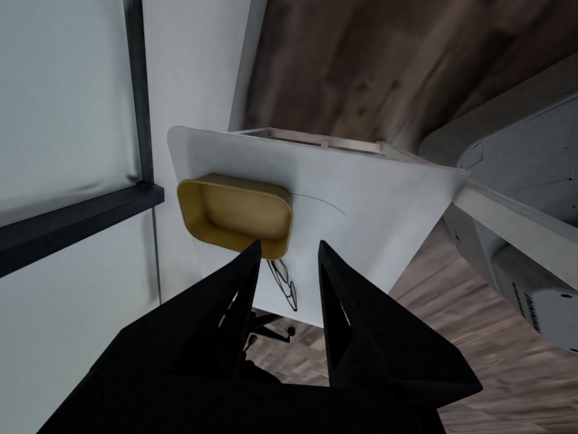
point column 278, row 82 camera depth - 54.9cm
the folded spectacles at column 278, row 265 depth (from camera) - 30.1cm
point column 359, row 215 compared to point column 526, row 121, nearer - point column 359, row 215
closer to viewer point column 272, row 100 vs the yellow-brown rectangular container at column 234, row 211 - the yellow-brown rectangular container at column 234, row 211
distance from the folded spectacles at column 278, row 265 to the yellow-brown rectangular container at column 234, row 211 - 12.3cm
